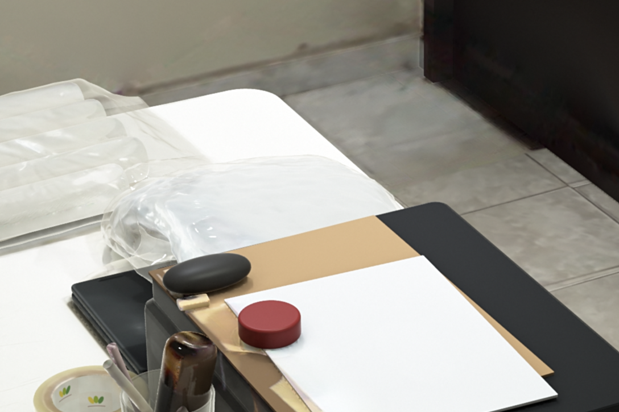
Prompt: Does a 0.13 metres opening suffice to grasp the short red cylinder seen at 284,323 across its width? Answer yes or no.
Response: yes

Prompt: Please tell me how long the black ellipsoid is.
Response: 0.09 metres

Prompt: Please report the distance between the lens and the short red cylinder seen at 284,323.
Response: 2.09 metres

Prompt: Report the depth value at the black ellipsoid.
Response: 2.19 metres

Prompt: The short red cylinder seen at 284,323 is how far from the black ellipsoid seen at 221,266?
Response: 0.12 metres

